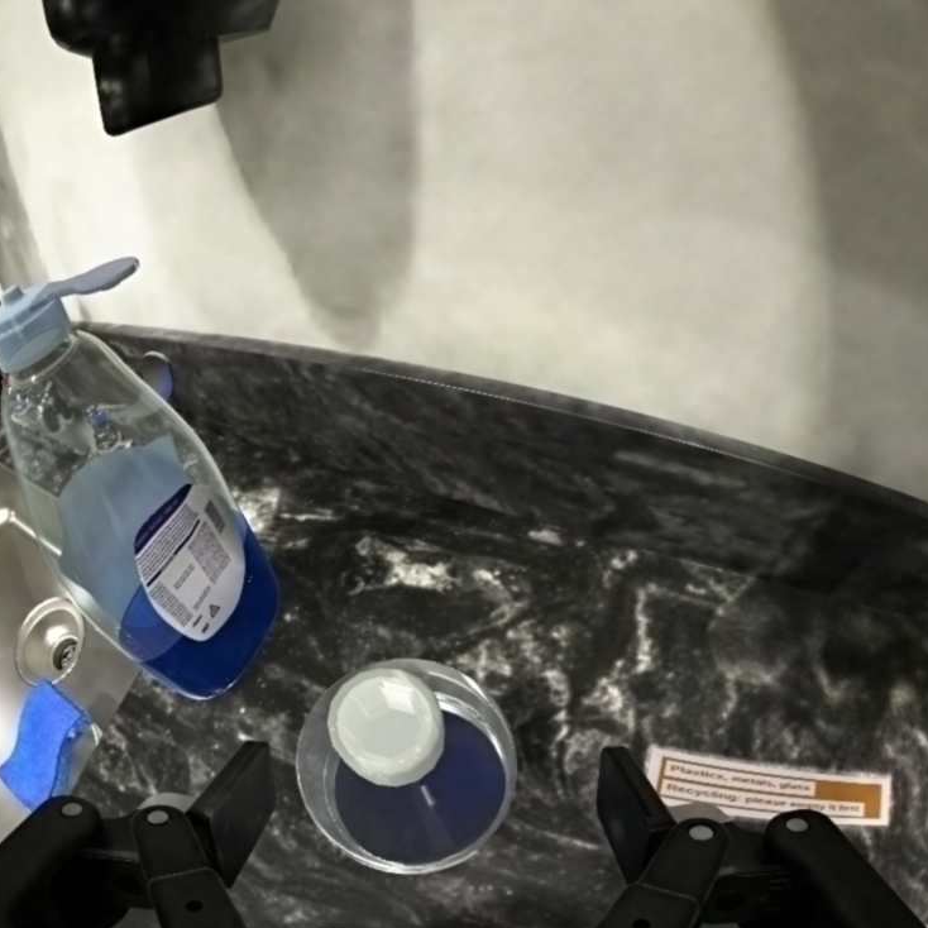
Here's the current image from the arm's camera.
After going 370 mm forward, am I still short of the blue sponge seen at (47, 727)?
No
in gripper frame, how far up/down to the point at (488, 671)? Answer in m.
Down: 0.029 m
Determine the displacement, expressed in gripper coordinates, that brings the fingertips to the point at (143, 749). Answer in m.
Left: 0.183 m, down: 0.081 m and forward: 0.107 m
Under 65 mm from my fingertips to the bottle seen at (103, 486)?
No
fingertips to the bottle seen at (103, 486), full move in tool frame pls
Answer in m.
Left: 0.125 m, up: 0.077 m and forward: 0.027 m
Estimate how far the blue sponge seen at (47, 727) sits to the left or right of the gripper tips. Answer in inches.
Left: 13.4 in
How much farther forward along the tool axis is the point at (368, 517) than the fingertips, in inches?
8.9 in
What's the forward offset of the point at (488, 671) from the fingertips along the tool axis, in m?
0.150 m
